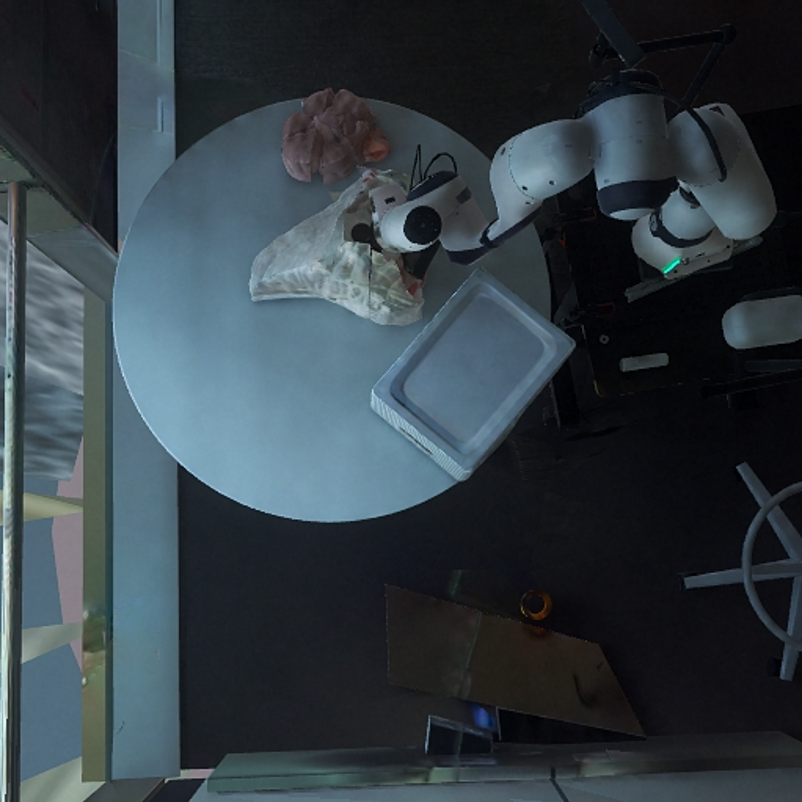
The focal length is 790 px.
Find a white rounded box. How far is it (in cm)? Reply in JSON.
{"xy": [749, 322], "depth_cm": 171.1}
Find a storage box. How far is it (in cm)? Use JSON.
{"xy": [459, 349], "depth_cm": 162.9}
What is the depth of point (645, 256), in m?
1.743
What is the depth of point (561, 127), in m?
1.182
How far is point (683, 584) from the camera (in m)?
2.418
